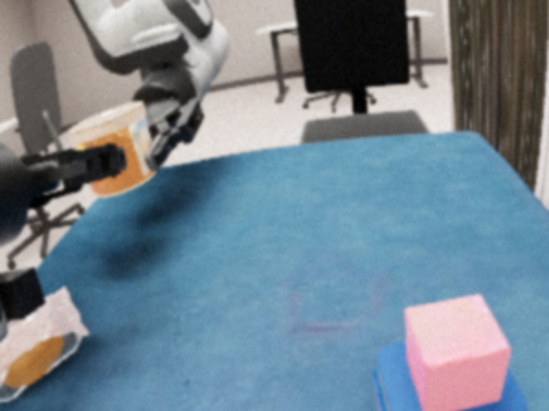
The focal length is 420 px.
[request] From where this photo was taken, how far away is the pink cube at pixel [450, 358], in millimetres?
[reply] Looks like 139 millimeters.
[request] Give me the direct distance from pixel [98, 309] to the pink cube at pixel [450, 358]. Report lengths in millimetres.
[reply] Roughly 341 millimeters.
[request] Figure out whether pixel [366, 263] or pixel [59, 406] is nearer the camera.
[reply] Pixel [59, 406] sits closer.
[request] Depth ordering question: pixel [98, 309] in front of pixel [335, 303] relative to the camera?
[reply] no
